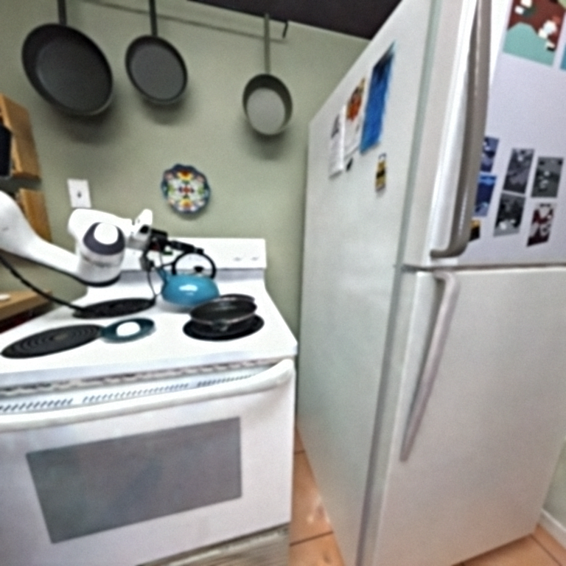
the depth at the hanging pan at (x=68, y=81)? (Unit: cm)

about 85.4 cm

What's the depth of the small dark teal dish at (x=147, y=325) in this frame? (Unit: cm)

about 66.0 cm

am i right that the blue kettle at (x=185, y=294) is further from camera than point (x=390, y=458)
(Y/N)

Y

